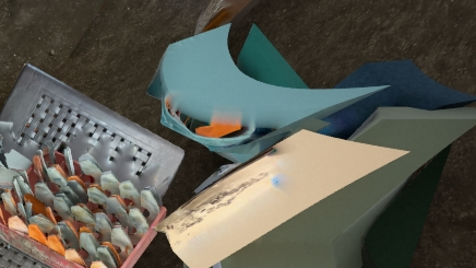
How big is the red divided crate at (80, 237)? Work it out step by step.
Actual size: about 45.3 cm
Edges: (13, 176), (141, 254)
Size in pixels = sqrt((141 - 13)^2 + (254 - 176)^2) = 150 px
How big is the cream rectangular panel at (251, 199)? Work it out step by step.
Actual size: about 65.7 cm
Edges: (171, 247), (353, 141)
Size in pixels = sqrt((353 - 171)^2 + (247 - 141)^2) = 211 px
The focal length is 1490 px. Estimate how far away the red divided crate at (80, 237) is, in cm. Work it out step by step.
Distance from the camera = focal length * actual size / size in pixels = 1490 * 45.3 / 150 = 450.0 cm
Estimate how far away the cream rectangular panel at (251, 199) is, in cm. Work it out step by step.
Distance from the camera = focal length * actual size / size in pixels = 1490 * 65.7 / 211 = 463.9 cm
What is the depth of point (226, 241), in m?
4.37
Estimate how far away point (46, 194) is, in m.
4.51
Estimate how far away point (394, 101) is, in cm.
489.7
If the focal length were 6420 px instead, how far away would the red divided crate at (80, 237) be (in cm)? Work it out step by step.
Distance from the camera = focal length * actual size / size in pixels = 6420 * 45.3 / 150 = 1938.8 cm
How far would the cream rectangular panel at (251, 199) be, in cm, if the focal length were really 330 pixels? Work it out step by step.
Distance from the camera = focal length * actual size / size in pixels = 330 * 65.7 / 211 = 102.8 cm
